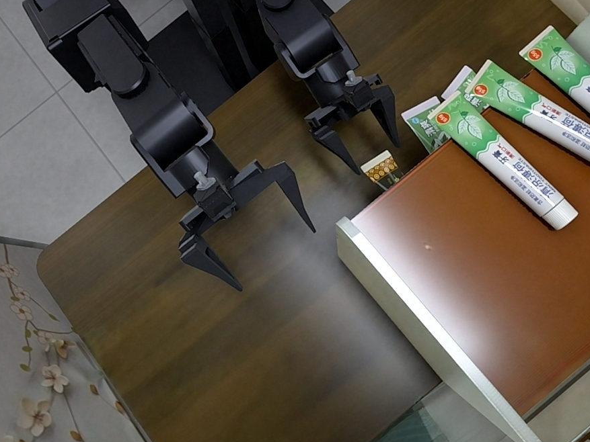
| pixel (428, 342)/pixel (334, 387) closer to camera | pixel (428, 342) |
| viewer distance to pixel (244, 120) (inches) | 34.6 |
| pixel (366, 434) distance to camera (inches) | 30.8 |
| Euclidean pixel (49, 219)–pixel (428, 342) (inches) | 60.4 |
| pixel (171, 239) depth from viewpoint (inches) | 33.8 |
